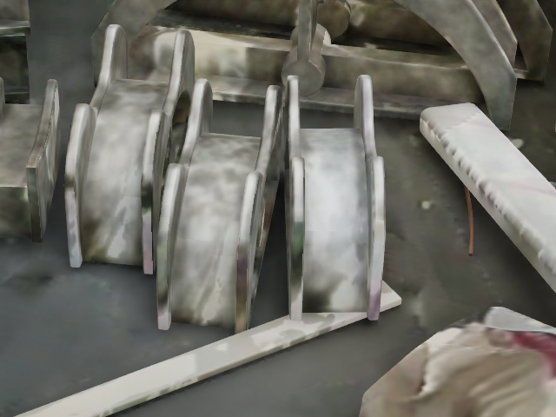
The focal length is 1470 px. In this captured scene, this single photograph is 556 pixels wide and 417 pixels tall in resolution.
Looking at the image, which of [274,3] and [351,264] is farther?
[274,3]

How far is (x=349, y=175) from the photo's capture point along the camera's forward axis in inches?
19.24

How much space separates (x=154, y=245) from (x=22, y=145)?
66 mm

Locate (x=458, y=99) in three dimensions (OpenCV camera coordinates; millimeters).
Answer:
(72, -44, 590)

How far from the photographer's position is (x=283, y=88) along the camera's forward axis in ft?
1.949

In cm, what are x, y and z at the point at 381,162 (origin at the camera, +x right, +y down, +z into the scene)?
(3.3, -1.5, 47.0)

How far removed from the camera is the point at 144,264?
1.647ft

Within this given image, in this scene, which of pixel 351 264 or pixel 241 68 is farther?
pixel 241 68

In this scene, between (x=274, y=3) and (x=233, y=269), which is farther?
(x=274, y=3)

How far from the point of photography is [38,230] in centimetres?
51.4

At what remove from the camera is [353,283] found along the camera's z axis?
48.2 centimetres

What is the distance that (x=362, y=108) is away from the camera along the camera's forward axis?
0.508 m

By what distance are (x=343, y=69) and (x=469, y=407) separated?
201 mm

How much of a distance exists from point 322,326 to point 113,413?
0.250ft

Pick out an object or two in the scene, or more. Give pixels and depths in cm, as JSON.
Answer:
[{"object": "short copper wire", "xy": [471, 231], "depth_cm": 52.7}, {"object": "off-white strip", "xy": [239, 348], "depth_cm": 47.1}, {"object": "white rectangular bar", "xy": [495, 184], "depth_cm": 50.7}, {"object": "grey metal bracket", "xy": [215, 186], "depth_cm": 48.4}]

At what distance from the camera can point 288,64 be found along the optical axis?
0.581 metres

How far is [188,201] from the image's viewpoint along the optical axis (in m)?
0.482

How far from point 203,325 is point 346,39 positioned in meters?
0.186
